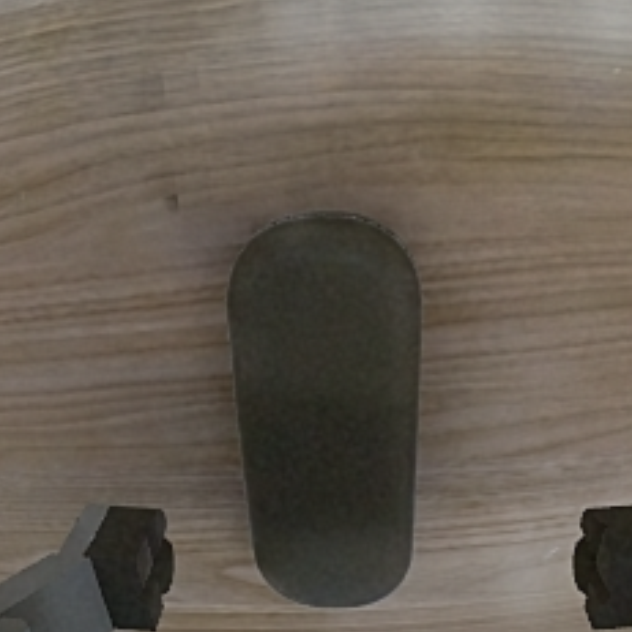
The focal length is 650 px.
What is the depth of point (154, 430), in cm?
25.5
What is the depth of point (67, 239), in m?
0.22
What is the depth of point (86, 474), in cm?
26.5
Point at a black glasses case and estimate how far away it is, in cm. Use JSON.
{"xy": [359, 324], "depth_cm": 19.9}
